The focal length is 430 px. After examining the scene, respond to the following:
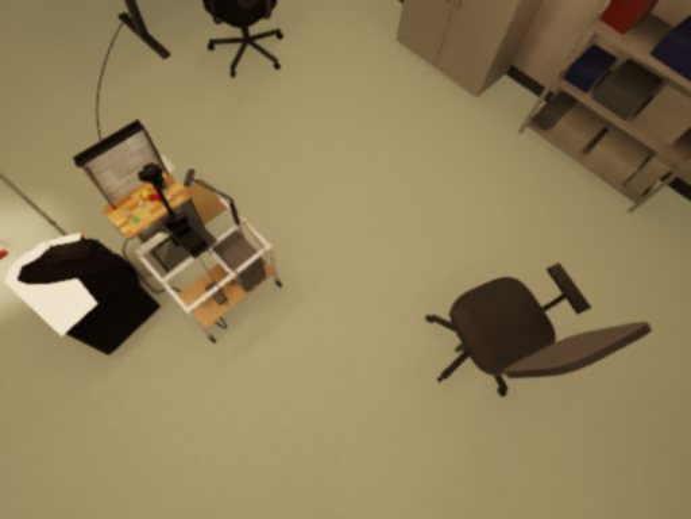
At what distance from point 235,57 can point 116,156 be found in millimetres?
1739

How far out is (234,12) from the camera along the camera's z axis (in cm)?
311.6

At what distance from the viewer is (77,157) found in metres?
1.97

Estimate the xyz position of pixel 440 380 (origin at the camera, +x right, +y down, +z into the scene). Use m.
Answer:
(0.560, 0.711, 2.521)

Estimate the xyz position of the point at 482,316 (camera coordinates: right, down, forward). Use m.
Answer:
(0.718, 0.301, 2.245)

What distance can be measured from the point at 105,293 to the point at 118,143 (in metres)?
0.74

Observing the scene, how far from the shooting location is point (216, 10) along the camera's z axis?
3.12 m

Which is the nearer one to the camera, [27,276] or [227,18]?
[27,276]

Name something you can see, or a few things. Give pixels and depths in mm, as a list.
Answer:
- black fabric [61,256]: 2192 mm
- bin [120,308]: 2318 mm

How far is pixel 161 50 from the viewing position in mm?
3523

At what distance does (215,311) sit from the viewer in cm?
248.4

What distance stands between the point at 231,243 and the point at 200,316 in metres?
0.48

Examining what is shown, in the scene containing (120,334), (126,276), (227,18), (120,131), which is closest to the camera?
(120,131)

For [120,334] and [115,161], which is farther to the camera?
[120,334]

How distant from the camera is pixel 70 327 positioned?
6.816 ft

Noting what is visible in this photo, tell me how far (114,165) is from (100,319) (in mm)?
795

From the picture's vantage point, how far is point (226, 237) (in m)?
2.29

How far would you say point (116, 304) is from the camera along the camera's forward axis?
7.433 feet
